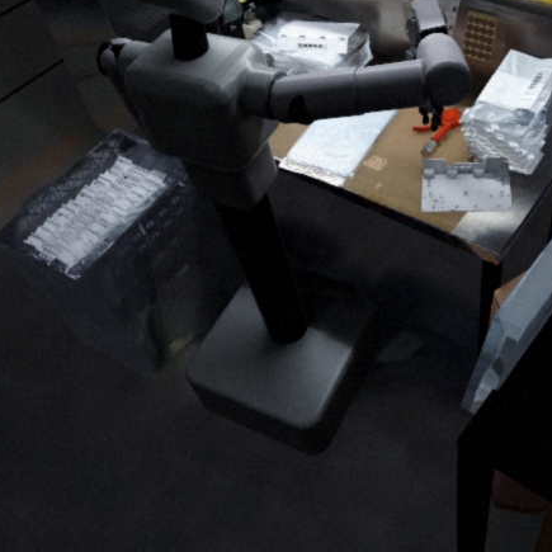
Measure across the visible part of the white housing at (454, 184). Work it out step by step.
True size ~ 21.8 cm
Edge pixels: (422, 184), (509, 184)
Size in pixels = 509 - 422 = 87 px
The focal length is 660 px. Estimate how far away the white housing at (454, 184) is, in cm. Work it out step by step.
Depth = focal length * true size / size in pixels = 660 * 21.8 / 87 = 165.4 cm
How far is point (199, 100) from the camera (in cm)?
124.3
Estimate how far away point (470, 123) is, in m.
1.645
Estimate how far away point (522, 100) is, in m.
1.600
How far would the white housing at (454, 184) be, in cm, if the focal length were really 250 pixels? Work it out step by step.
Depth = focal length * true size / size in pixels = 250 * 21.8 / 87 = 62.6 cm
